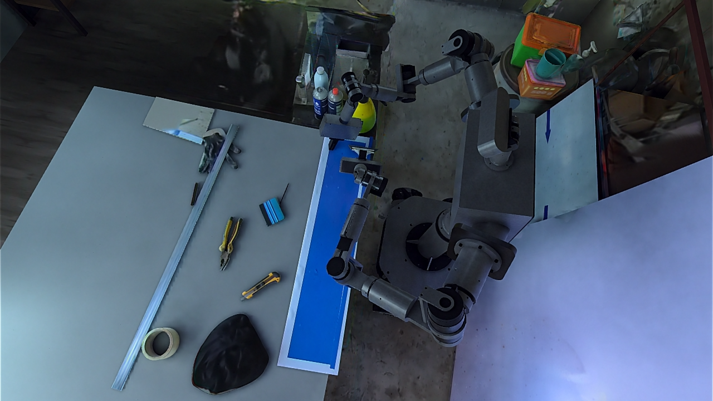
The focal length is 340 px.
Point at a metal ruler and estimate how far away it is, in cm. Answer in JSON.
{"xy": [144, 326], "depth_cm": 114.4}
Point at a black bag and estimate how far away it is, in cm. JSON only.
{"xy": [242, 356], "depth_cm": 110.3}
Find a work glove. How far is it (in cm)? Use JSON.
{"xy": [218, 135], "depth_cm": 139.1}
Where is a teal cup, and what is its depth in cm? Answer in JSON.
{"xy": [556, 59], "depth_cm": 177.6}
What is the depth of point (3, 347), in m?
1.107
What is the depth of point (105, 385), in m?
1.084
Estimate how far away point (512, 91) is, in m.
1.976
